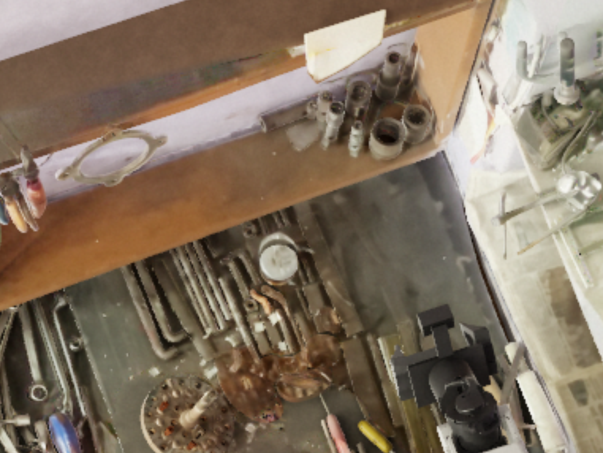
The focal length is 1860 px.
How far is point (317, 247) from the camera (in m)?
2.753
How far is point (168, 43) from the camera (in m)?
2.308
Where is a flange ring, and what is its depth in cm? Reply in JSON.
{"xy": [108, 138], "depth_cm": 226.5}
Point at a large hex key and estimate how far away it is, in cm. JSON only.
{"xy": [163, 323], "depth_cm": 267.2}
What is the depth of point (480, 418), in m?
2.285
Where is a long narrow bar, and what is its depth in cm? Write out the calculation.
Position in the image: (393, 398)
Edges: (371, 336), (399, 425)
Size in pixels = sqrt((399 - 371)^2 + (425 - 336)^2) = 93 px
Physical size ≈ 14.1 cm
Distance from the camera = focal length * physical size / size in pixels = 1860 * 14.1 / 93 = 282.0 cm
